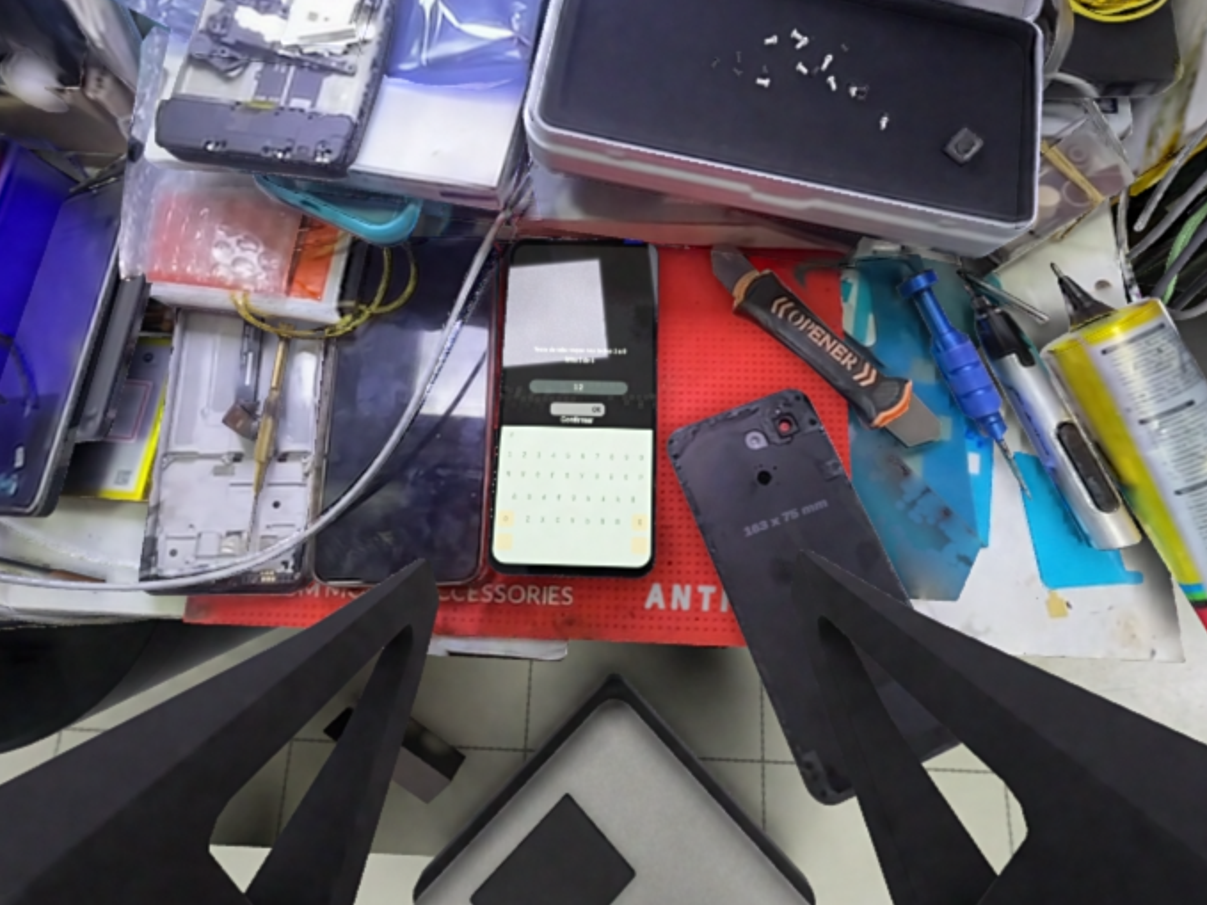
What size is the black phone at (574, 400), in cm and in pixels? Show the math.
Physical span: about 16.2 cm
Opposite edges: (570, 577), (579, 238)
Span in pixels = sqrt((579 - 570)^2 + (577 - 238)^2) = 339 px
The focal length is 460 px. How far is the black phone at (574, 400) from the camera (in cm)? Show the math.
Distance from the camera = focal length * physical span / span in pixels = 460 * 16.2 / 339 = 22.0 cm
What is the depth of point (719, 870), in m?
0.673
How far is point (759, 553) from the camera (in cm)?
20.3
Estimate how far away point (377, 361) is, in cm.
21.8
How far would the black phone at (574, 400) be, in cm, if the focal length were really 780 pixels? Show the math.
Distance from the camera = focal length * physical span / span in pixels = 780 * 16.2 / 339 = 37.3 cm
